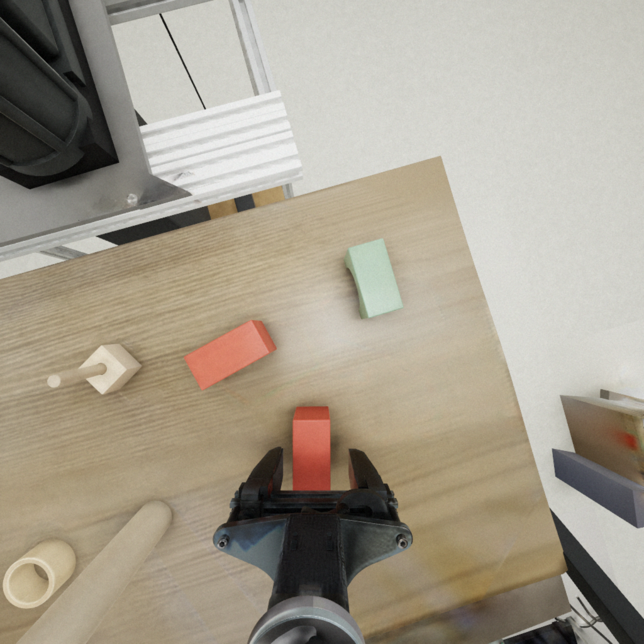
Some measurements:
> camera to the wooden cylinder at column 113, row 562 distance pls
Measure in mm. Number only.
147
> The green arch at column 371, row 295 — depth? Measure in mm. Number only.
173
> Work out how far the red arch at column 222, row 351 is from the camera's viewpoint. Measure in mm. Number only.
168
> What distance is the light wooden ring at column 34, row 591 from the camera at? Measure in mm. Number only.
184
